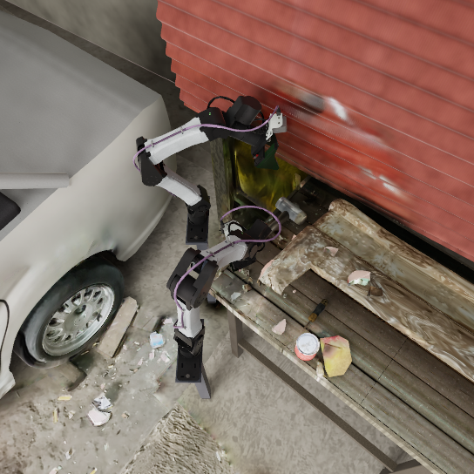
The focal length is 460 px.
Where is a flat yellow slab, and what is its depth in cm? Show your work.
Pixel: (339, 354)
Endpoints: (333, 336), (340, 375)
Size in the image = sqrt((340 - 333)^2 + (375 - 336)^2) = 40 px
Real size ≈ 12.3 cm
Distance from the camera = focal length * real size / size in the image = 460 * 12.3 / 40 = 141.4 cm
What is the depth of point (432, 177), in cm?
128.5
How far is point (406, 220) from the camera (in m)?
1.497
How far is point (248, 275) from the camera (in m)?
1.620
